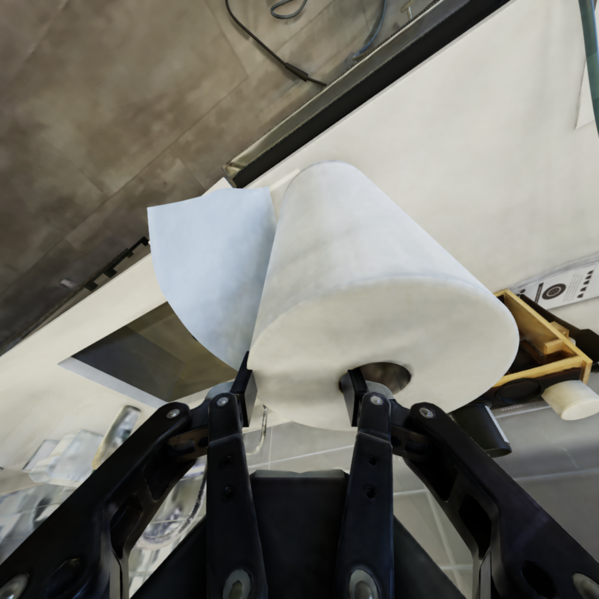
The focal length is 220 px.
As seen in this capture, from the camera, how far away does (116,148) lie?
1039mm

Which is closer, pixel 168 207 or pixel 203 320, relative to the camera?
pixel 168 207

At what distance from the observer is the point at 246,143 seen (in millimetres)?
1036

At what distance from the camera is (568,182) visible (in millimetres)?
370

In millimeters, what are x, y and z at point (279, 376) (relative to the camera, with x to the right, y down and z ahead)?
(-11, 43, 124)

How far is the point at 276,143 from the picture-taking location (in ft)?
1.202

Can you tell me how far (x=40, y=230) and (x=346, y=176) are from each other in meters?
1.885

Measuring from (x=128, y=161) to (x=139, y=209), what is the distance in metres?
0.228

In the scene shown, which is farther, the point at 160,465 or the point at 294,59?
the point at 294,59

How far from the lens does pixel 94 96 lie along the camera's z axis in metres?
0.924

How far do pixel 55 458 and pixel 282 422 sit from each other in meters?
0.938

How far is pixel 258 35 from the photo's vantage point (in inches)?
32.54

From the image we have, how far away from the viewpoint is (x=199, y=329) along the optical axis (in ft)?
0.509

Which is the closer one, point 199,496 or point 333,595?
point 333,595

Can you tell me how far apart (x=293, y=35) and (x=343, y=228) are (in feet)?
3.856

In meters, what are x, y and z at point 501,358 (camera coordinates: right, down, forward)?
(0.102, 0.030, 0.113)

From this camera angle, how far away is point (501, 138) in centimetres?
33.0

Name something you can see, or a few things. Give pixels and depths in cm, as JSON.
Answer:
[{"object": "white paper towel roll", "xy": [346, 270], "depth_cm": 9.3}, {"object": "black round disc", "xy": [530, 396], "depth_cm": 42.2}, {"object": "short white cylinder", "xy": [568, 392], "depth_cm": 38.5}]
